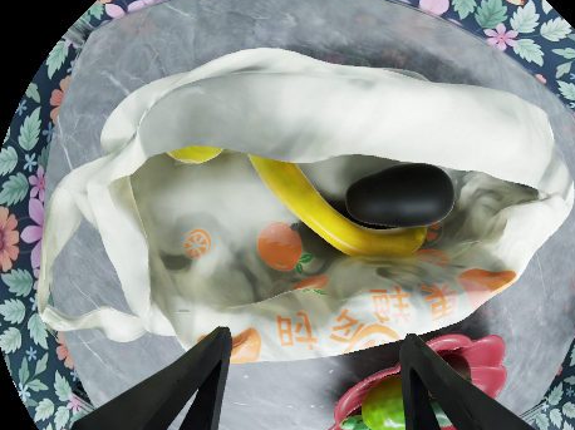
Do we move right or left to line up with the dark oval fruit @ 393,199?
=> right
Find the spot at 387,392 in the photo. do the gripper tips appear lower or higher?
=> higher
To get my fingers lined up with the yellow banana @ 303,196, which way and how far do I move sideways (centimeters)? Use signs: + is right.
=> -1.1
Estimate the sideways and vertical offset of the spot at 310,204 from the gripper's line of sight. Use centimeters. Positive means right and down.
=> [-0.5, -2.9]
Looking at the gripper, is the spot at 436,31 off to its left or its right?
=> right
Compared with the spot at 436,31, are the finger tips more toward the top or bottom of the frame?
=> bottom
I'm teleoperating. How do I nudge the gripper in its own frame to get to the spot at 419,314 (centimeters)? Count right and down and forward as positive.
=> [6.4, 1.5, 3.0]
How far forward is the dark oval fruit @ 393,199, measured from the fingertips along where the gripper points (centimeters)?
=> 9.1
